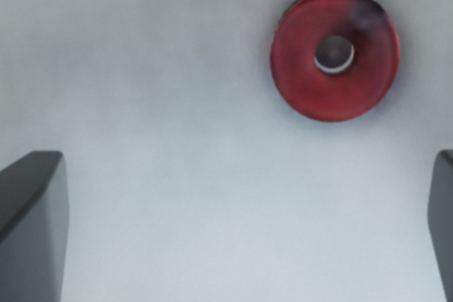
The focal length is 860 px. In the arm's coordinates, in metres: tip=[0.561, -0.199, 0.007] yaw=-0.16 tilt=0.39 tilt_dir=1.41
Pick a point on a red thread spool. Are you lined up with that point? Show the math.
Red thread spool: pixel (373, 39)
Where the gripper would land: (231, 161)
Error right in the picture ≈ 0.022 m
Error up in the picture ≈ 0.021 m
Picture right, in the arm's axes = (cos(yaw), sin(yaw)) = (cos(-0.16), sin(-0.16)) = (0.987, -0.159)
Picture up, in the arm's axes = (-sin(yaw), cos(yaw)) = (0.159, 0.987)
Move = error right × picture right + error up × picture up = 0.022 × (0.987, -0.159) + 0.021 × (0.159, 0.987) = (0.025, 0.017) m
Goal = tip + move = (0.561, -0.199) + (0.025, 0.017) = (0.586, -0.182) m
Length of the move = √(0.025² + 0.017²) = 0.030 m
Lined up (within 0.02 m)? 0.030 ≥ 0.02, so no
